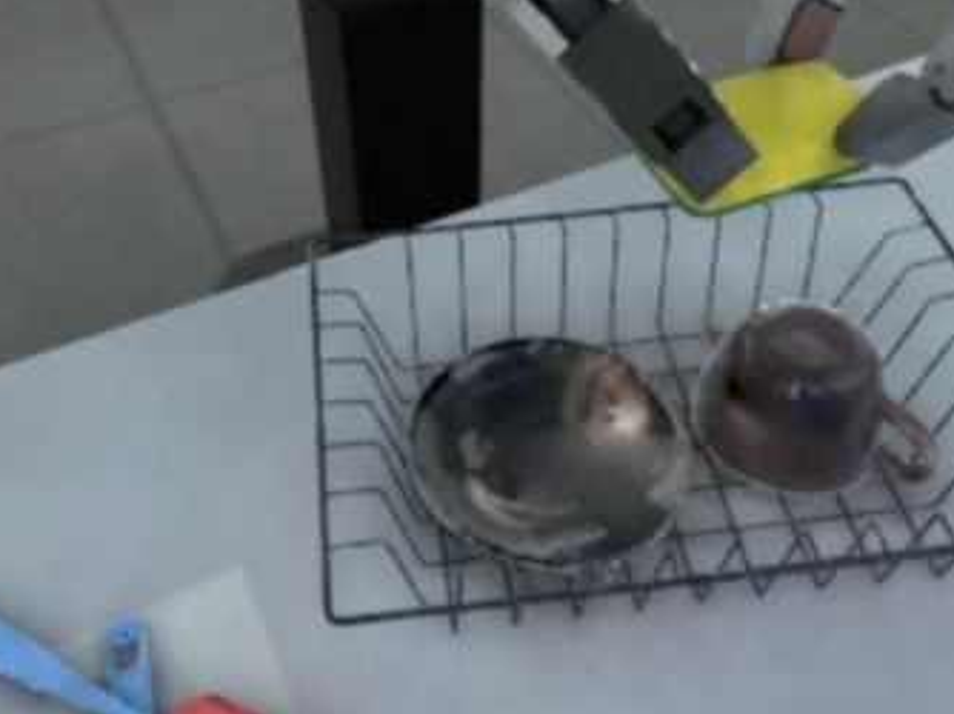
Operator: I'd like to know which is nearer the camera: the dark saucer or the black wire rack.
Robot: the black wire rack
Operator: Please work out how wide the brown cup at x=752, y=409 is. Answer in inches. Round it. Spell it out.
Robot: four inches
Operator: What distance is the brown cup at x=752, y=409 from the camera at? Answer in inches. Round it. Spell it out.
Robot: twenty-two inches
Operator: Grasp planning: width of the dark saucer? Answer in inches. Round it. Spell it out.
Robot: six inches
